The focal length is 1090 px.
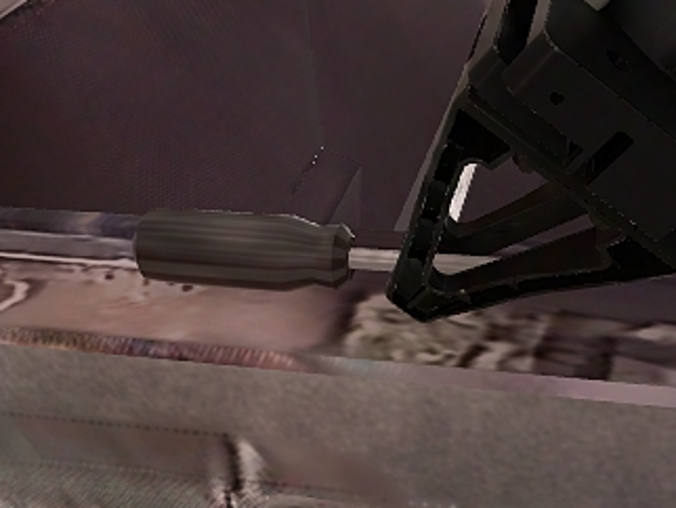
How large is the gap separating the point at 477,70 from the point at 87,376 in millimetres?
189

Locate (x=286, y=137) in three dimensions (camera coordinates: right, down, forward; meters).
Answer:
(-0.042, -0.097, 0.904)

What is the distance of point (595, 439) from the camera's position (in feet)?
1.00

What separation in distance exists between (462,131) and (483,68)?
28 mm

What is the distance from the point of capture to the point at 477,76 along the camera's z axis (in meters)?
0.21

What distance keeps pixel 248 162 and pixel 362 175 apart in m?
0.20

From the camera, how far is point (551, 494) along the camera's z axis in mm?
321

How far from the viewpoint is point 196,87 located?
0.72 metres

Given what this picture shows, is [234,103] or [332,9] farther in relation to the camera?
[332,9]

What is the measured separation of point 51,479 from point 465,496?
14.5 centimetres

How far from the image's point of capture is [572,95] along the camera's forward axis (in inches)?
7.47

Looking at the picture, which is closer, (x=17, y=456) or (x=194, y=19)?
(x=17, y=456)

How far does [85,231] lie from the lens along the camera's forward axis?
34.1cm

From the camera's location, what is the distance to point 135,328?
0.29m

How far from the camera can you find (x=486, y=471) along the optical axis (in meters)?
0.32

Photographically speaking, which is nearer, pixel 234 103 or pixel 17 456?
pixel 17 456

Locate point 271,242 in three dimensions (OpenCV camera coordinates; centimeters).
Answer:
(-1.7, -0.3, 28.9)
